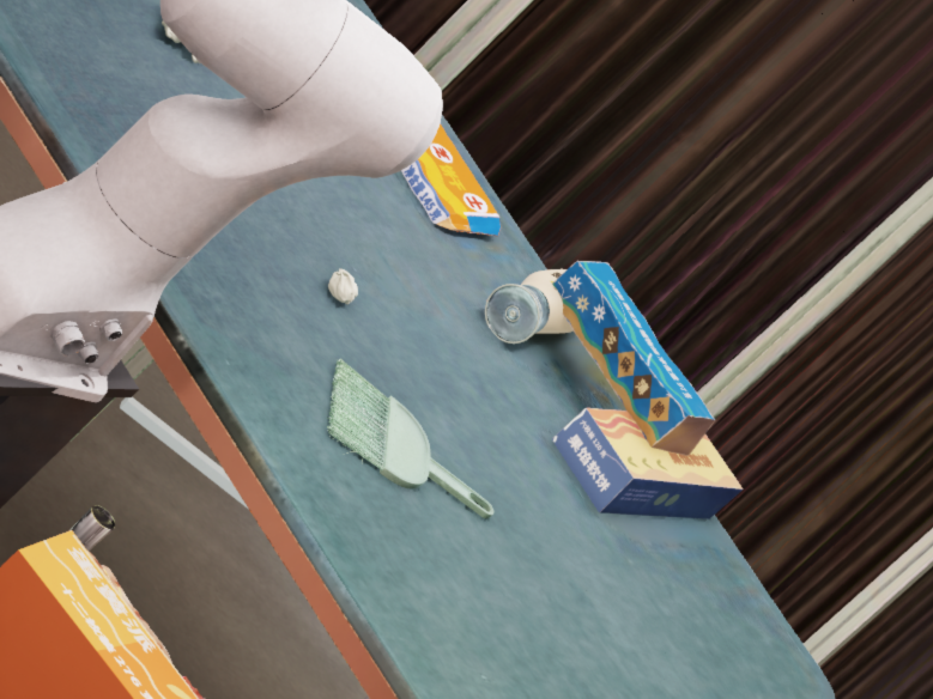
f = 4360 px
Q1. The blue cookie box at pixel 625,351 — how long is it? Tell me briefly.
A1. Approximately 0.22 metres.

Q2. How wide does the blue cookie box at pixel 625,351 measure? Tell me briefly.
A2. The blue cookie box at pixel 625,351: about 0.07 metres.

